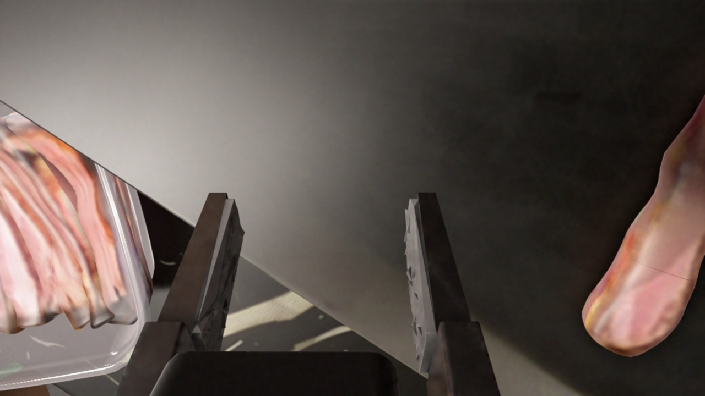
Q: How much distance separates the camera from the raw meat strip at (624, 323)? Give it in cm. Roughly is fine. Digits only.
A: 21
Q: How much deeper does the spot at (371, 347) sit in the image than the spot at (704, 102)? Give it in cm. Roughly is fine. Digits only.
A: 19
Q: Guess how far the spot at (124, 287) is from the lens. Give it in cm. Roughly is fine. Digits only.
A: 32
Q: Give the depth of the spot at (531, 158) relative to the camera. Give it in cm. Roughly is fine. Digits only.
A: 21
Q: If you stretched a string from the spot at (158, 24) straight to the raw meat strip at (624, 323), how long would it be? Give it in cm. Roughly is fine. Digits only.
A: 23
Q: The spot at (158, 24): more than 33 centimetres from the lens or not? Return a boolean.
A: false
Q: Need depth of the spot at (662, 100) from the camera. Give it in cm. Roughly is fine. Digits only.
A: 20
